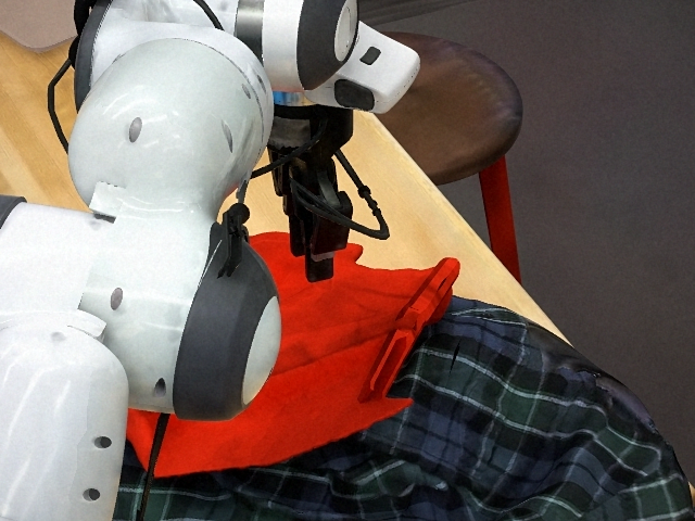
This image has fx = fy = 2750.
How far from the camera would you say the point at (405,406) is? 2.13 metres
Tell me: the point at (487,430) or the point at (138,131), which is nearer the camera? the point at (138,131)
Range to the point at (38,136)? 2.82 metres
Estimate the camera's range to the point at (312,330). 2.24 metres
